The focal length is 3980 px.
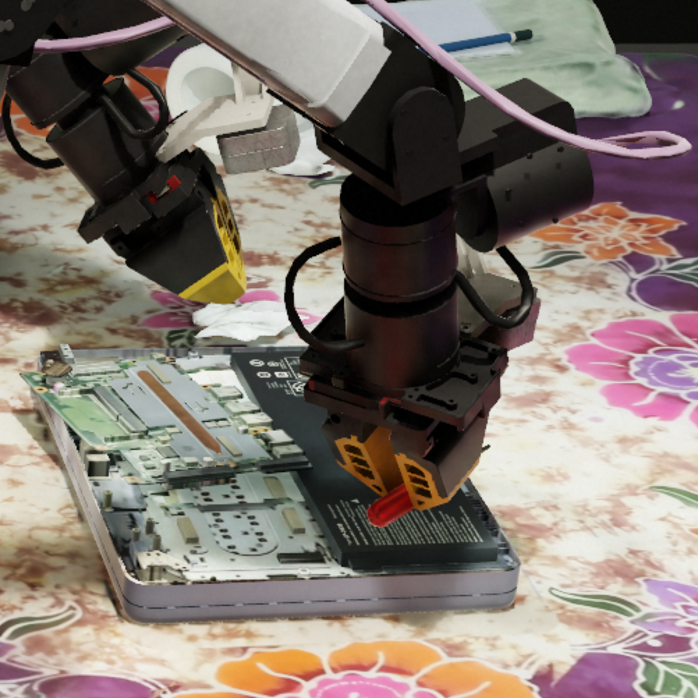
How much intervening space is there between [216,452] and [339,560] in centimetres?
11.5

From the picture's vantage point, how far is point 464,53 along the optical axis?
2.802 m

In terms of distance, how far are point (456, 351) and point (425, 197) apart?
9.8cm

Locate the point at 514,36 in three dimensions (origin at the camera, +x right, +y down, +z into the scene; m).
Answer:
(0.118, -0.222, 2.833)

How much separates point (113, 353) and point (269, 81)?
47.0 cm

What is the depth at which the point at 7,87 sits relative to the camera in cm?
227.4

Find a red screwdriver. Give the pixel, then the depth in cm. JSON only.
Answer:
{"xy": [397, 499], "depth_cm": 206.2}

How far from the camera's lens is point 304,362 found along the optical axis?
2.024m

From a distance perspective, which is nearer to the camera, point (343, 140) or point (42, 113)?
point (343, 140)

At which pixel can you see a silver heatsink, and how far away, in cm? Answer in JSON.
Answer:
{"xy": [167, 408], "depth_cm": 221.5}

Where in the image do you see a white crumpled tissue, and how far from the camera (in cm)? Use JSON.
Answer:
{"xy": [237, 315], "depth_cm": 241.1}

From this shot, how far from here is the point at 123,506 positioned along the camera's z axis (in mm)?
2134

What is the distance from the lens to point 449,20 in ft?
9.409

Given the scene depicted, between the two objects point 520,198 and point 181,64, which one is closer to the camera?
point 520,198

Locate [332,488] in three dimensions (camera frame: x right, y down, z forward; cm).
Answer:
(-0.9, 7.5, 215.5)

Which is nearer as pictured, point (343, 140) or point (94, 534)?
point (343, 140)

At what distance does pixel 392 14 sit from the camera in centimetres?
189.5

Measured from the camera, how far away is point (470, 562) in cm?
210.6

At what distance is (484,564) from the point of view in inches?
82.95

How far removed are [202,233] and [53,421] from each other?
0.468ft
